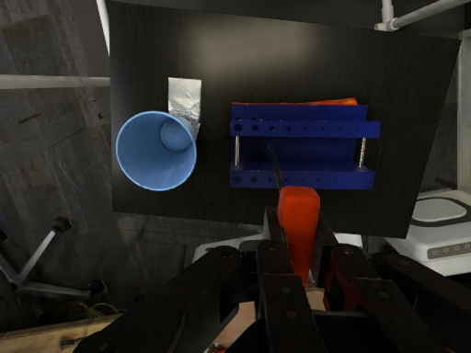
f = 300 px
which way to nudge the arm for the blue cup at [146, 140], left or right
left
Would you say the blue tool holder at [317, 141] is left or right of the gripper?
right
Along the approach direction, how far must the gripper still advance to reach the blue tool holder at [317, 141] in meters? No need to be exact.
0.31
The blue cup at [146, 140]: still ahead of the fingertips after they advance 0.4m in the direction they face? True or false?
false
